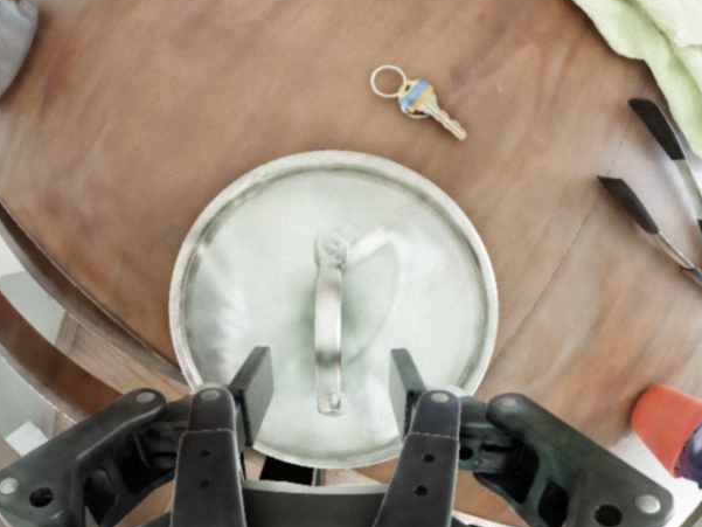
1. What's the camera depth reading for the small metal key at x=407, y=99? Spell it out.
twenty centimetres
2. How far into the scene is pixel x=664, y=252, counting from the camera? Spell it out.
twenty-two centimetres
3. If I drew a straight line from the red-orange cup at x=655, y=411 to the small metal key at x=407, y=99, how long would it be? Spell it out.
thirty-five centimetres
